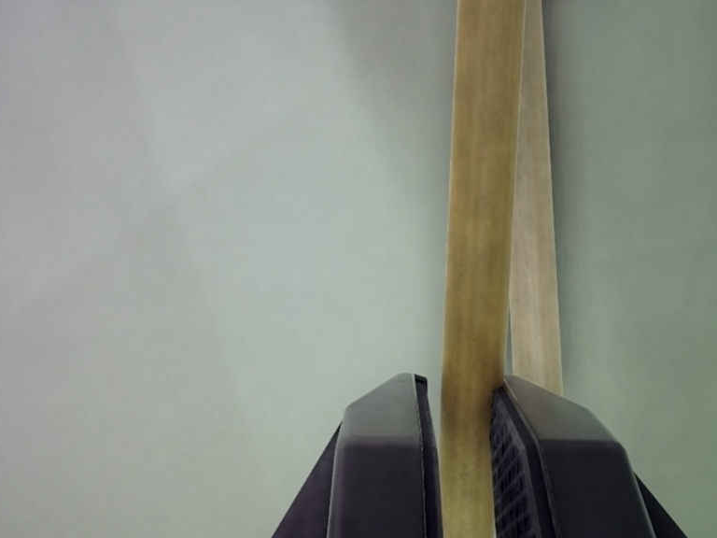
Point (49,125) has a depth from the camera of 5.6 inches.
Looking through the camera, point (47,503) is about 6.6 inches away.
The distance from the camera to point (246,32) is 5.4 inches.
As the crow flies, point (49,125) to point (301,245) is 1.7 inches.
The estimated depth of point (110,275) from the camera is 6.0 inches.
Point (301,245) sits 5.8 inches from the camera.
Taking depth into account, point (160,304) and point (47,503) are 1.8 inches apart.
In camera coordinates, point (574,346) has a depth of 5.9 inches.
